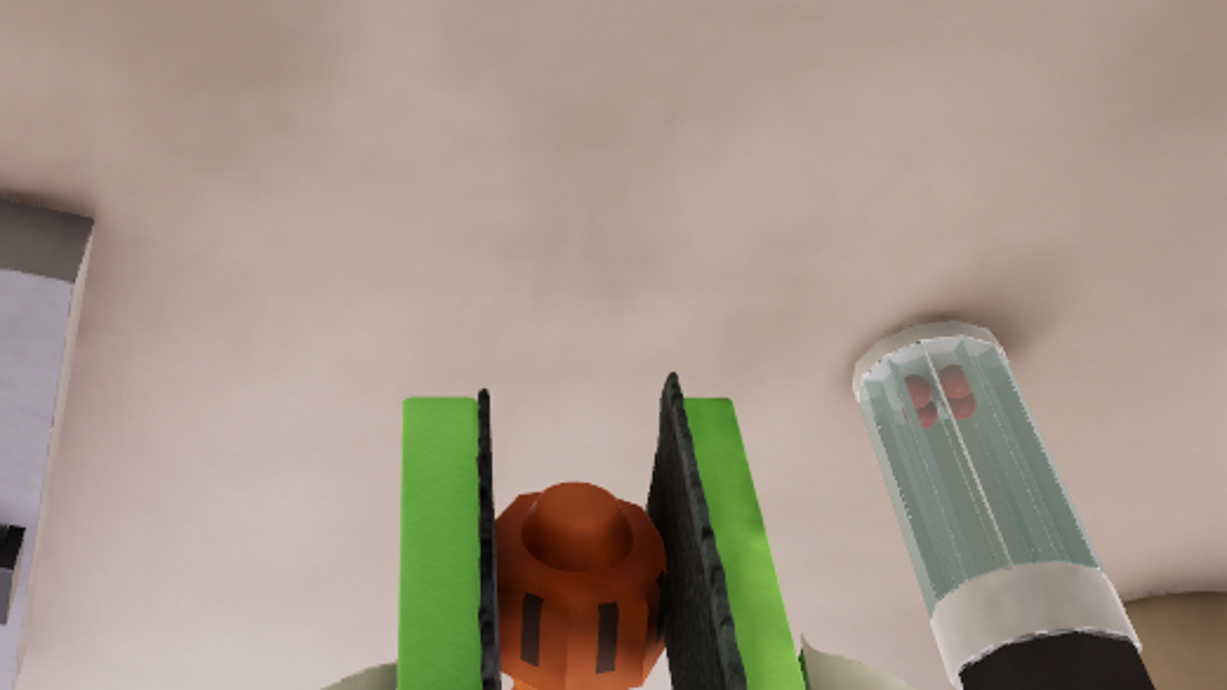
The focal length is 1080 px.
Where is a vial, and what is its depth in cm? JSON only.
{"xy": [926, 420], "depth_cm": 18.0}
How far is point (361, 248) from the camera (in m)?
0.175
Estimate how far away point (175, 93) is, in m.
0.152
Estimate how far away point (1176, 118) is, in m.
0.160
